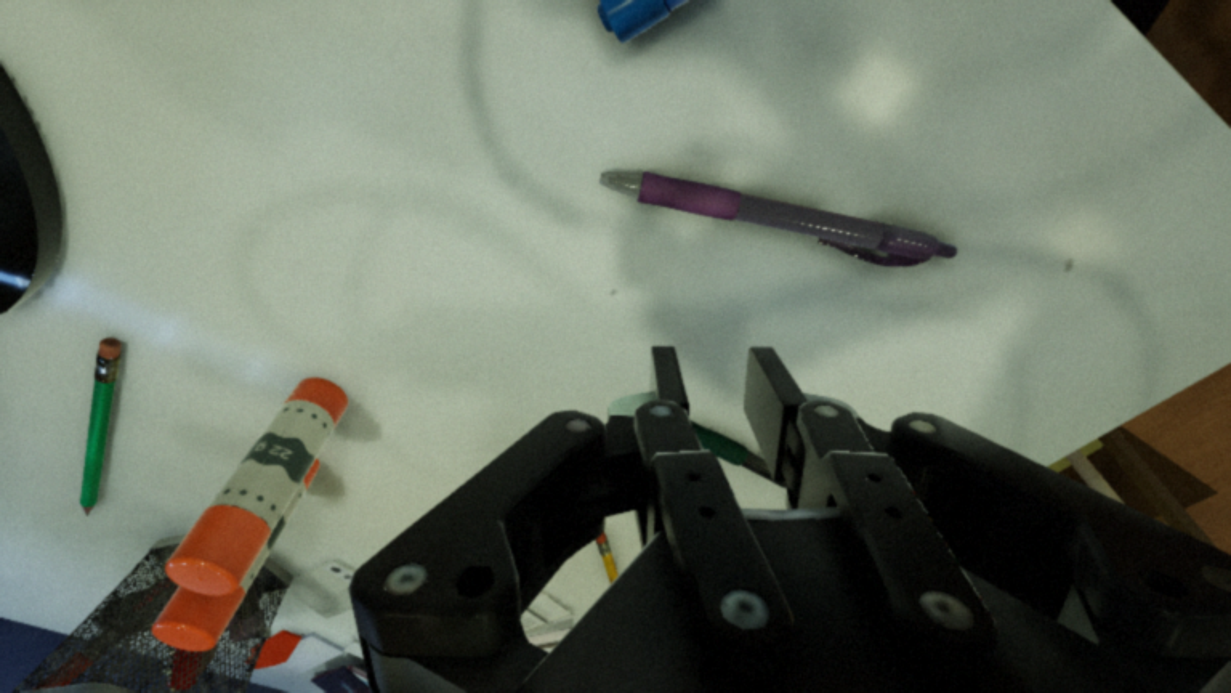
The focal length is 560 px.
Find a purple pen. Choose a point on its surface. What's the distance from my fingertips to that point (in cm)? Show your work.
Where the fingertips would meet: at (708, 379), depth ≈ 17.1 cm
Purple pen: at (898, 241), depth ≈ 21.6 cm
Ahead = object depth − fingertip depth = 21.6 − 17.1 = 4.5 cm
Right of the fingertips ≈ 8.0 cm
Down from the fingertips ≈ -5.0 cm
Straight-line distance = √(ahead² + right² + down²) = √(4.5² + 8.0² + (-5.0)²) = 10.5 cm
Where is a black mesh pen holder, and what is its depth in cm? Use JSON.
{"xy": [273, 578], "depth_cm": 41.4}
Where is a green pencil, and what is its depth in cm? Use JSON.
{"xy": [100, 430], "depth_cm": 31.3}
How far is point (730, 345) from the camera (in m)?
0.265
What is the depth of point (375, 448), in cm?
32.3
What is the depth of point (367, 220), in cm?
23.4
